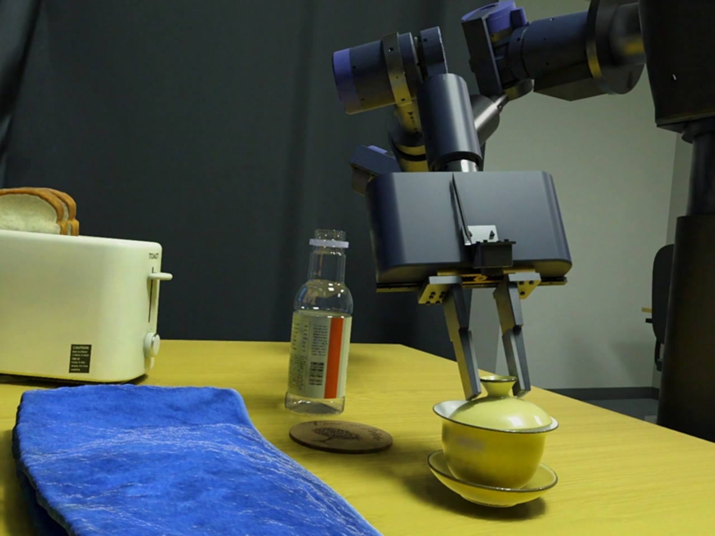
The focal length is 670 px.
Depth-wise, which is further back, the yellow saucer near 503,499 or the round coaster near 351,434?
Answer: the round coaster
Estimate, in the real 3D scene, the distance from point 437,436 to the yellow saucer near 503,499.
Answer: 7.7 in
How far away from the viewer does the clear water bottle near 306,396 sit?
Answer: 26.7 in
